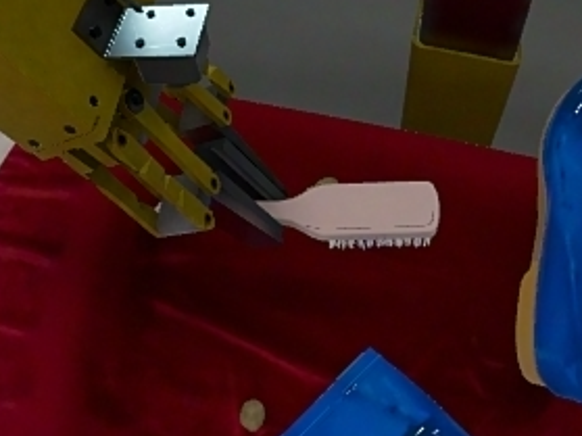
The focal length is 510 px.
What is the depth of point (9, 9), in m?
0.141
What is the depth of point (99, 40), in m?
0.175
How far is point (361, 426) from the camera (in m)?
0.397
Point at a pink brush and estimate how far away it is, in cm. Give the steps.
Pixel: (372, 215)
Edge pixels: (273, 218), (440, 212)
Size in pixels = sqrt((440 - 273)^2 + (218 - 212)^2) = 167 px
Actual size: about 9.5 cm
Depth = focal length * actual size / size in pixels = 510 * 9.5 / 167 = 29.0 cm
